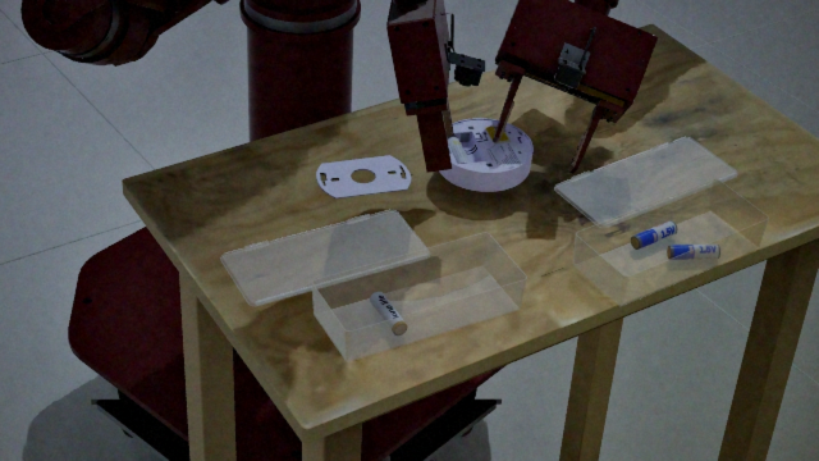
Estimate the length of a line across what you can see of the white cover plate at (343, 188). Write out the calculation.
Actual size ≈ 9.4 cm
Opposite edges: (317, 182), (408, 171)
Size in the image = sqrt((408 - 317)^2 + (182 - 171)^2) = 92 px
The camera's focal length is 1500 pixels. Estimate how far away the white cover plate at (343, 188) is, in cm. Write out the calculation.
Depth = focal length * actual size / size in the image = 1500 * 9.4 / 92 = 153.3 cm
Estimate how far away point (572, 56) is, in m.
1.47
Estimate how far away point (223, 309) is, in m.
1.34
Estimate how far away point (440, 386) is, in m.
1.30
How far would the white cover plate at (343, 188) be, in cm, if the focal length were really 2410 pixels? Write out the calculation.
Depth = focal length * actual size / size in the image = 2410 * 9.4 / 92 = 246.2 cm
